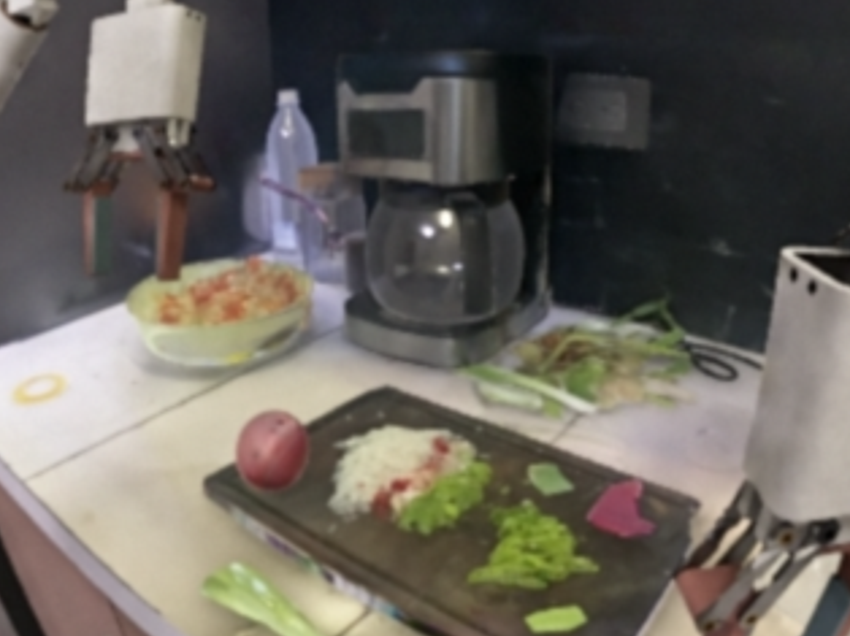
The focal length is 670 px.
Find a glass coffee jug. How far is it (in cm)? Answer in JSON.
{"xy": [450, 282], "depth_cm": 65.5}
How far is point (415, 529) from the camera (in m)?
0.438
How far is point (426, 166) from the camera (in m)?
0.611
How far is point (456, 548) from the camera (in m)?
0.419
